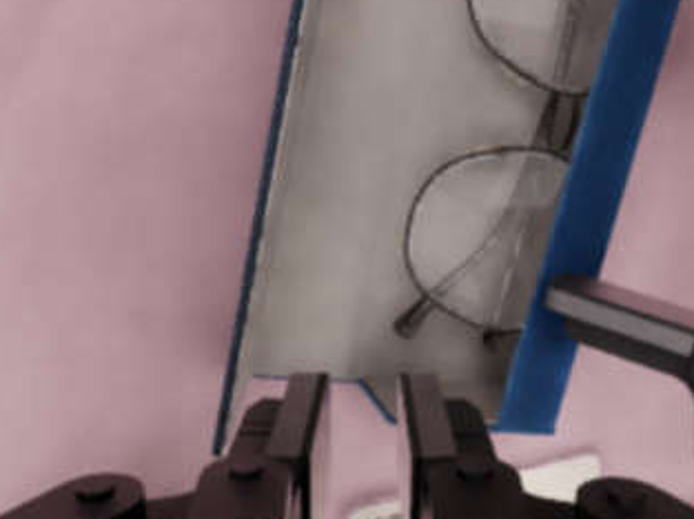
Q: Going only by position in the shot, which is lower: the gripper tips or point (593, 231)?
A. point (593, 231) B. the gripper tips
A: B.
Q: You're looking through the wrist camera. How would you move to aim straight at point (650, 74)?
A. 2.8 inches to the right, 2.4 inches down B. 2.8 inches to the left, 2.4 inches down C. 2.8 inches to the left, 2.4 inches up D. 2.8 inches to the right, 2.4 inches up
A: D.
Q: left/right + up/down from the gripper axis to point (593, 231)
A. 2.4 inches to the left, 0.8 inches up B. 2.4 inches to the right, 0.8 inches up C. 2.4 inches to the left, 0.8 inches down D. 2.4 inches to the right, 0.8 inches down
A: B.
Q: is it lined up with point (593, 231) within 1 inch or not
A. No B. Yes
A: A.
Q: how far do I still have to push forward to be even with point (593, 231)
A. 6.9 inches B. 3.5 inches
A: B.
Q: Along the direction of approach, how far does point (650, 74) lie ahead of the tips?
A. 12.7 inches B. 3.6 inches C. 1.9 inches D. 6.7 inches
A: B.
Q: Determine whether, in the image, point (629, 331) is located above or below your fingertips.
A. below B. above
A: B.
